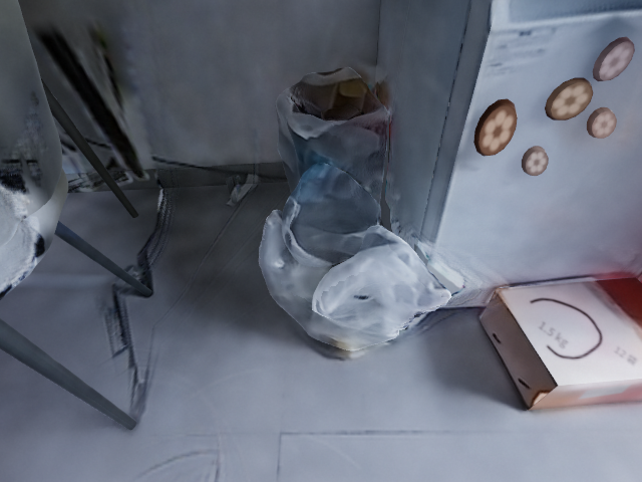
| closer: the translucent bag at x=368, y=299 or the spot at pixel x=377, y=186 | the translucent bag at x=368, y=299 |
| more remote of the spot at pixel x=272, y=279 and the spot at pixel x=346, y=282 | the spot at pixel x=272, y=279 |
| camera depth of the spot at pixel x=524, y=330 | 58.4 cm |
| d(the translucent bag at x=368, y=299, the spot at pixel x=581, y=285) | 42.9 cm |
